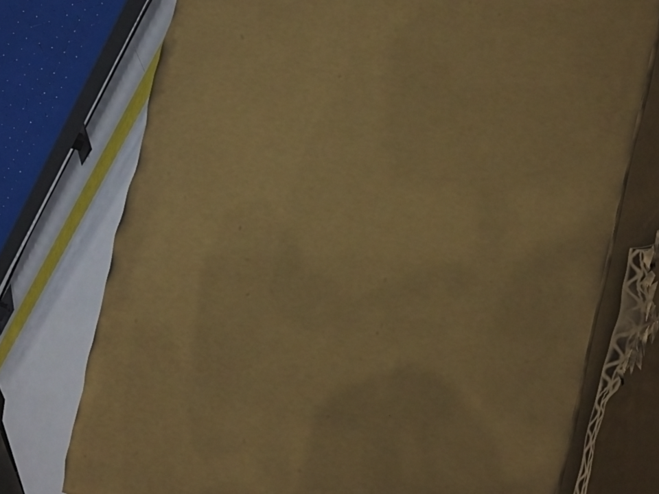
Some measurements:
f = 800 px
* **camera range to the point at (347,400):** 19.6 centimeters
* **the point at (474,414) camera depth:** 19.5 centimeters
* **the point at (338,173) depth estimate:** 20.0 centimeters
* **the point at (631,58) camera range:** 19.9 centimeters
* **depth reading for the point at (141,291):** 19.9 centimeters
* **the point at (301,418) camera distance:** 19.6 centimeters
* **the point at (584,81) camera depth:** 20.0 centimeters
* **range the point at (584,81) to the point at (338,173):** 6.4 centimeters
